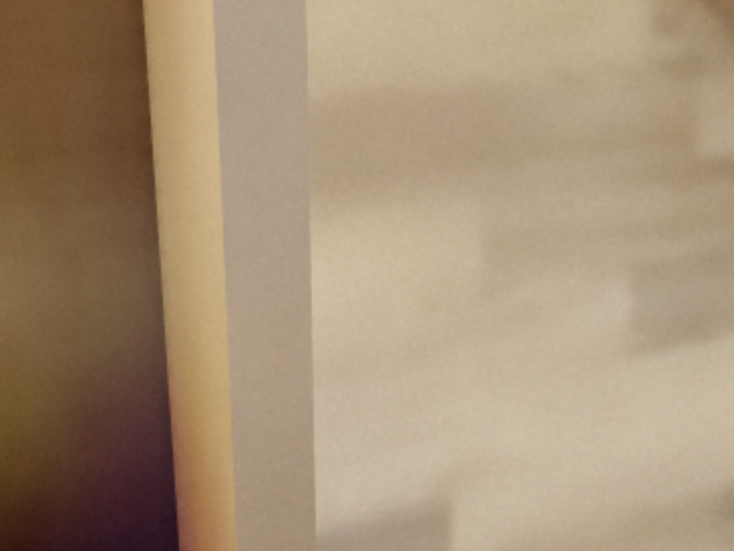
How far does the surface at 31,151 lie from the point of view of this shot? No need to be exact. Around 21in
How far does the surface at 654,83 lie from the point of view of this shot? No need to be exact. Around 33in
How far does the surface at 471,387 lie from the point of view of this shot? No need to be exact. Around 33in
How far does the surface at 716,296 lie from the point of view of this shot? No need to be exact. Around 37in
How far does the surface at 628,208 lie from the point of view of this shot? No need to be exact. Around 34in
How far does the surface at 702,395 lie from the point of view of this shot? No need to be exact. Around 38in
